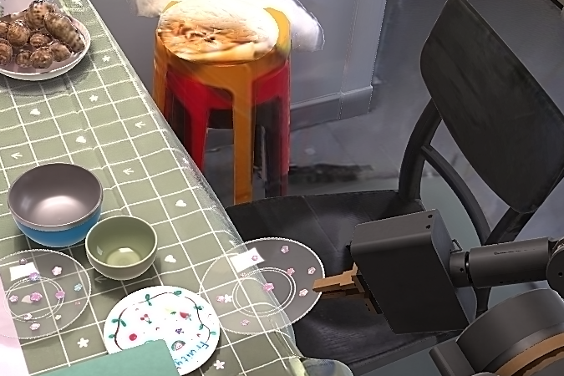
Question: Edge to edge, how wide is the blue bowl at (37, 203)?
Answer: Roughly 12.3cm.

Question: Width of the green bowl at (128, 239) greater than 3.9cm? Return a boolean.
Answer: true

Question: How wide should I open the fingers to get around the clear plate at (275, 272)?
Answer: 14.7cm or so.

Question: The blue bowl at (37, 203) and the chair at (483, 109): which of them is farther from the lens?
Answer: The chair is more distant.

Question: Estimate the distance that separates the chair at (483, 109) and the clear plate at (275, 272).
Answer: Roughly 58.3cm.

